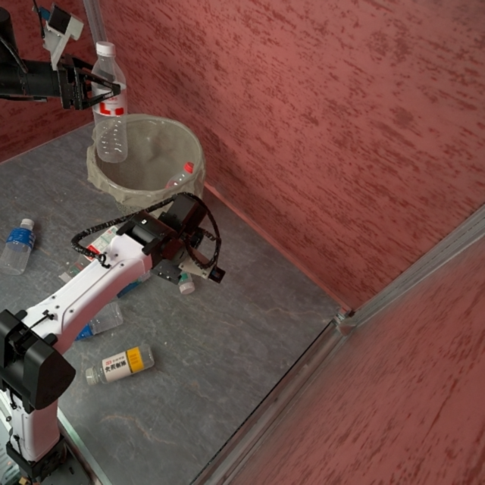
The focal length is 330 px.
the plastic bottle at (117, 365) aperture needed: 5.3 cm.
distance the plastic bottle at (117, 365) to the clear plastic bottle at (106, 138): 50.6 cm.
